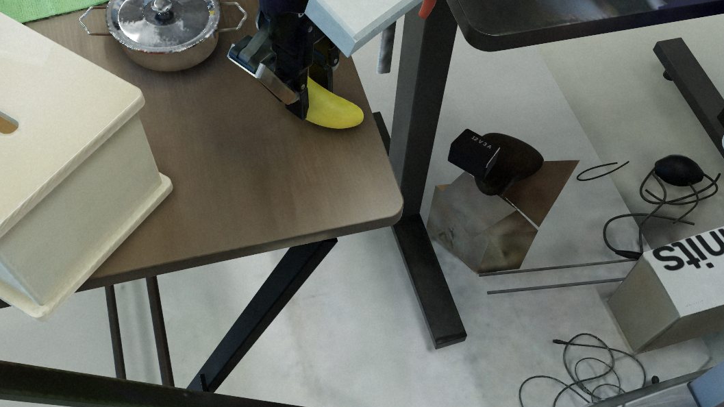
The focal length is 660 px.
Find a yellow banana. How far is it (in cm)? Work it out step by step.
Location: (333, 108)
Edge pixels: (319, 125), (336, 95)
Size in pixels = √((336 - 319)² + (125 - 95)²) = 34 px
Physical size ≈ 3.0 cm
Depth = focal length · physical size / size in pixels = 660 · 3.0 / 34 = 58.2 cm
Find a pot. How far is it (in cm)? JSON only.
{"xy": [191, 58], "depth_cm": 59.3}
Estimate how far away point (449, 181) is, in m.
1.440
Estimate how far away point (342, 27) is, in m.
0.383
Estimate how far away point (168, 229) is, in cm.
52.8
